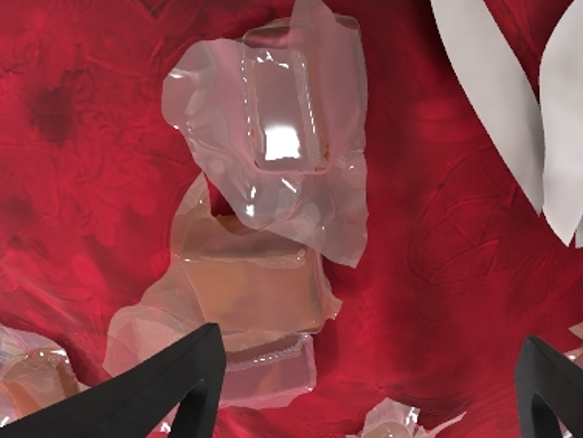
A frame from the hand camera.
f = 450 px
Guess how far the surface at [574, 36] is from the lens. (Unit: cm) No need to be exact. Format: JSON
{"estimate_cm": 16}
Is the surface at [549, 28] less than 47 cm from the camera? Format: JSON
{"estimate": true}
Is the surface at [438, 174] nearer than 34 cm to the camera or not? Format: JSON
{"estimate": true}
What's the 3D distance the surface at [549, 28] to the surface at [389, 334] (cm)? No need to be exact. Format: JSON
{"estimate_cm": 22}
